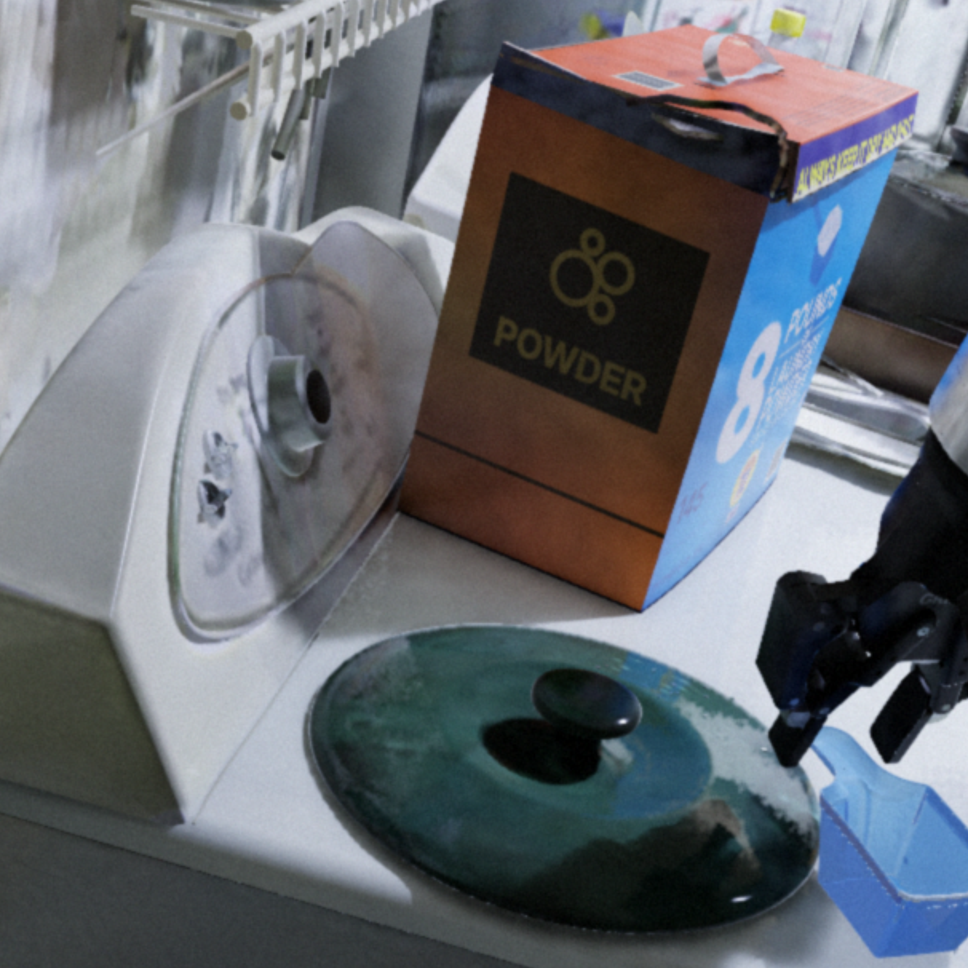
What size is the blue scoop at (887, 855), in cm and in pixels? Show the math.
Real size ≈ 8.8 cm
Edge pixels: (826, 787), (964, 940)
Apparent size = √((964 − 826)² + (940 − 787)²) = 206 px
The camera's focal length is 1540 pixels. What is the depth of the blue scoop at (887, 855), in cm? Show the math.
Depth = focal length × real size / apparent size = 1540 × 8.8 / 206 = 65.8 cm
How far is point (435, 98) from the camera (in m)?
2.181
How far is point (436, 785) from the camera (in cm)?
67.1
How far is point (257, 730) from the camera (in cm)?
69.8
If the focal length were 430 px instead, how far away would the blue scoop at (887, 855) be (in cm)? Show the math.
Depth = focal length × real size / apparent size = 430 × 8.8 / 206 = 18.4 cm
